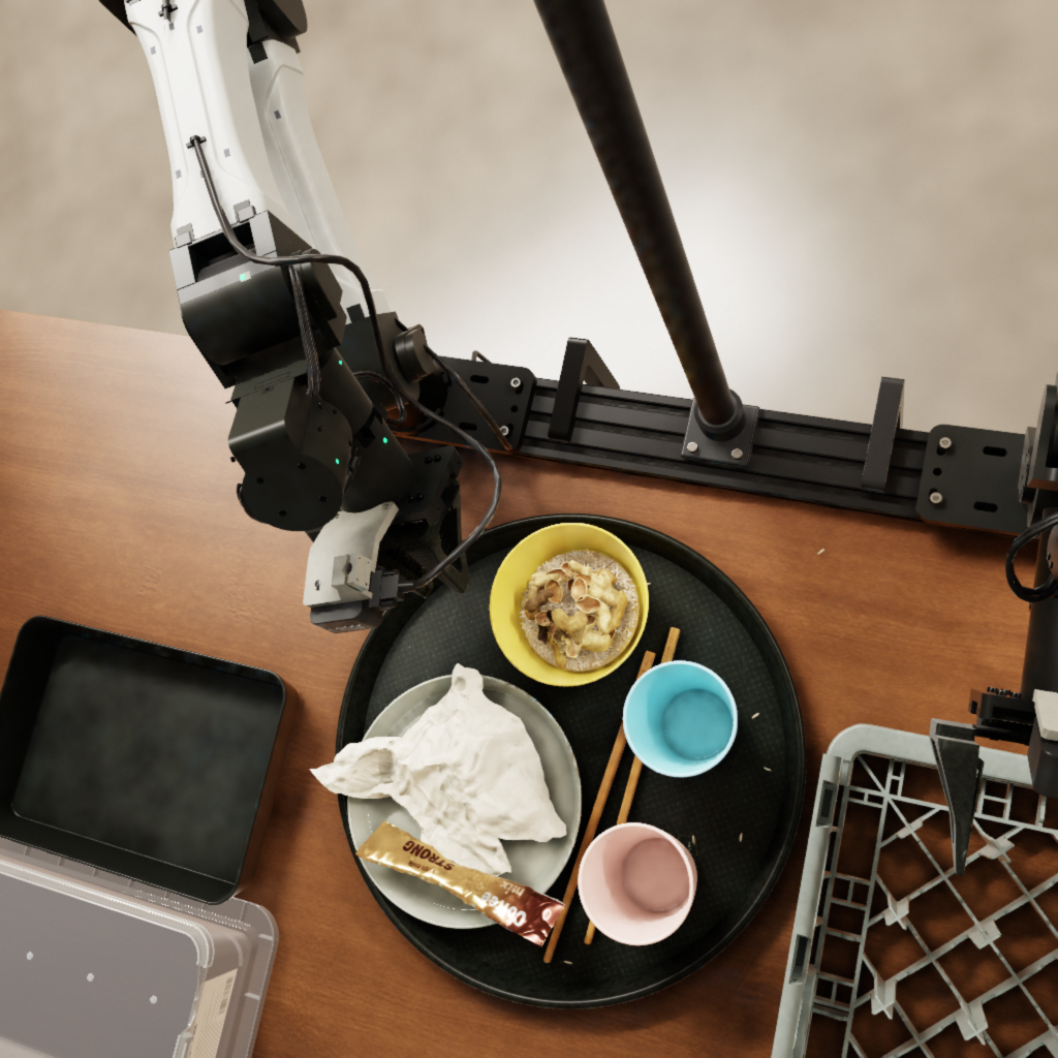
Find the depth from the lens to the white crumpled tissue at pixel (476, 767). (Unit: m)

0.854 m

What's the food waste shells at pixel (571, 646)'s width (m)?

0.066 m

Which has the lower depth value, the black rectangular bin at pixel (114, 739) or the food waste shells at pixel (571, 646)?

the food waste shells

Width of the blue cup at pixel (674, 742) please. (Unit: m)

0.076 m

